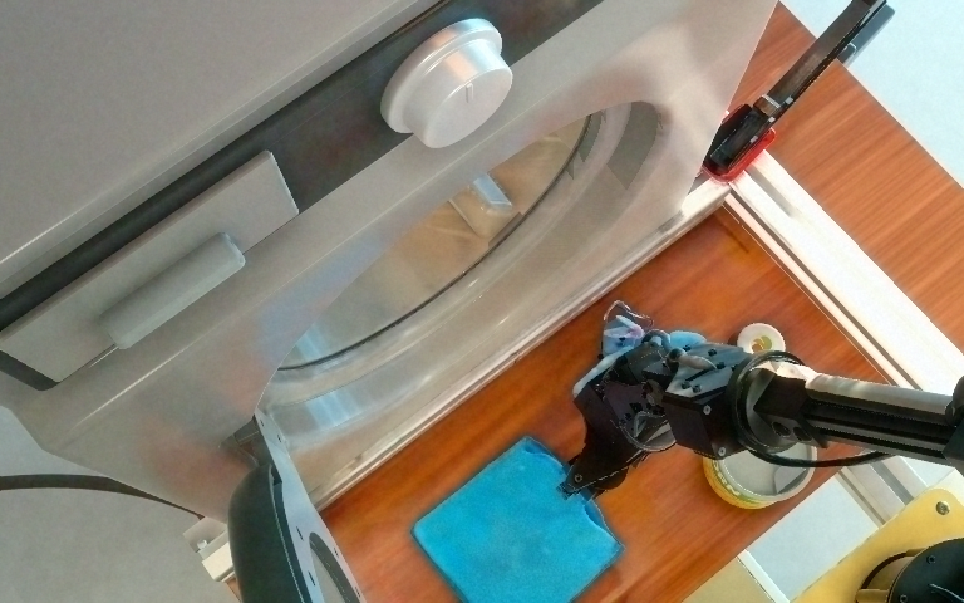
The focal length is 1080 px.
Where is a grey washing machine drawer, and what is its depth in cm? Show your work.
Position in the image: (146, 298)
Endpoints: (26, 365), (287, 186)
Apparent size = √((287 - 26)² + (365 - 186)²) = 316 px
Real size ≈ 10.1 cm
Distance = focal length · real size / apparent size = 1080 · 10.1 / 316 = 34.5 cm
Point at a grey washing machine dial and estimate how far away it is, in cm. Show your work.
Position in the image: (467, 83)
Endpoints: (403, 132), (500, 35)
Apparent size = √((500 - 403)² + (132 - 35)²) = 137 px
Real size ≈ 4.8 cm
Distance = focal length · real size / apparent size = 1080 · 4.8 / 137 = 37.8 cm
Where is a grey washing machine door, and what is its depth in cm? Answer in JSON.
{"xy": [303, 560], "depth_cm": 45.5}
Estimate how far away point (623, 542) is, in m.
0.752
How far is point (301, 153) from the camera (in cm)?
36.2
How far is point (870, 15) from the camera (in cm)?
82.0
